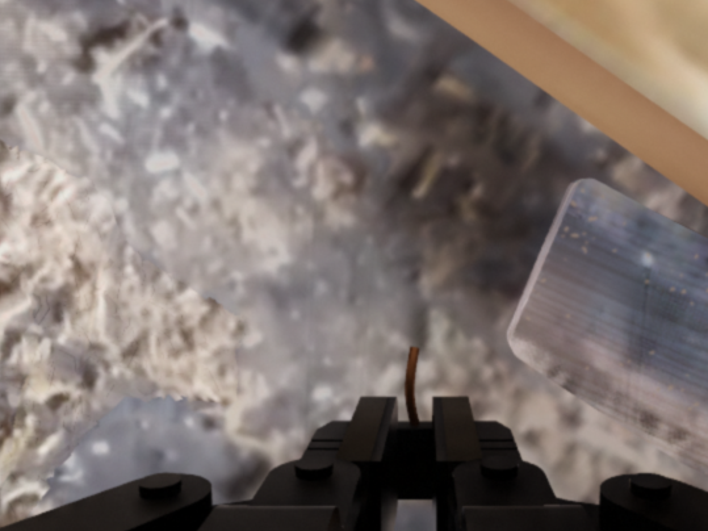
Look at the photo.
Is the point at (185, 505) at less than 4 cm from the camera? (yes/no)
no
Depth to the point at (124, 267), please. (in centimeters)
24.3 cm
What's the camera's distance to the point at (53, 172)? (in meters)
0.243 m
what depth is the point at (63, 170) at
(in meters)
0.242 m
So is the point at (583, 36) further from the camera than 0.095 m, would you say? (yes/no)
yes
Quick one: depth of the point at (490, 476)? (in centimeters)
9.2 cm
